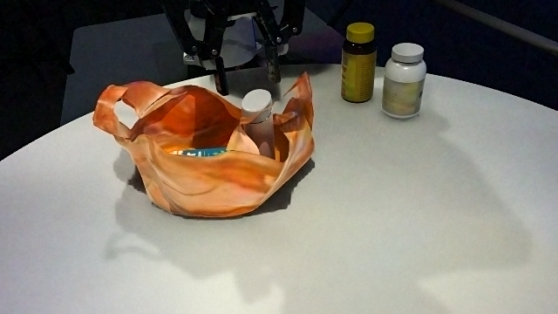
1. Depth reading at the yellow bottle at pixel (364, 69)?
630 millimetres
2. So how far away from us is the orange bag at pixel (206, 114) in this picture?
601 millimetres
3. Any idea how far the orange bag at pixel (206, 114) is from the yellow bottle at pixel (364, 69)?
236 millimetres
